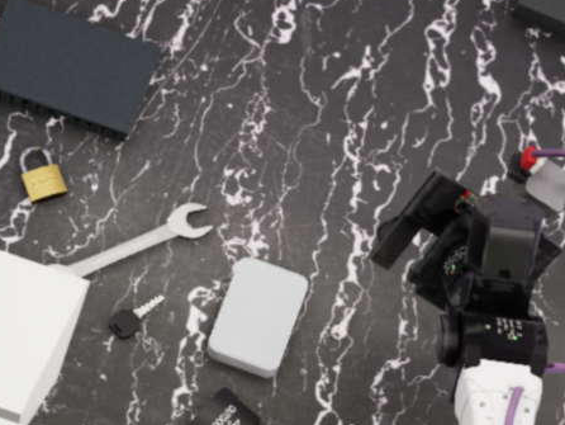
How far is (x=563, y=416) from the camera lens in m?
2.235

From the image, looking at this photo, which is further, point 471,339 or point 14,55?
point 14,55

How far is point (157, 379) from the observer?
7.216ft

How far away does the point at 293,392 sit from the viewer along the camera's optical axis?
2.211 meters

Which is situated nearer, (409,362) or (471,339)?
(471,339)

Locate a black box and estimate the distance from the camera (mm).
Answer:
[95,62], 2312 mm

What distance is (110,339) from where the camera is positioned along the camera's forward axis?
2.212m

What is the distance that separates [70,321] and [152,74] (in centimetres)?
119.4

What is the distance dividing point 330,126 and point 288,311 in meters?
0.220

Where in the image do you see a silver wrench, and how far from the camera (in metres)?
[175, 221], 2.266 metres

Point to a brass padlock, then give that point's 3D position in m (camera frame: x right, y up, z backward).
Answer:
(42, 187), at (-0.231, 0.024, -2.257)

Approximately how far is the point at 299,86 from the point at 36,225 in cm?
30.6

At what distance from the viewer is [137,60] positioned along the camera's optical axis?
231.9 cm

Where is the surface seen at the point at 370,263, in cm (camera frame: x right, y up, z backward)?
(8.6, -4.9, -228.0)

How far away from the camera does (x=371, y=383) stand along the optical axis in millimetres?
2225

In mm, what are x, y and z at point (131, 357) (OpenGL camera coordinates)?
(-142, -136, -2206)

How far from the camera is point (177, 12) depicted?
2376mm

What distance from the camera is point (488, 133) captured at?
92.91 inches

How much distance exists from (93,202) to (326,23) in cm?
31.6
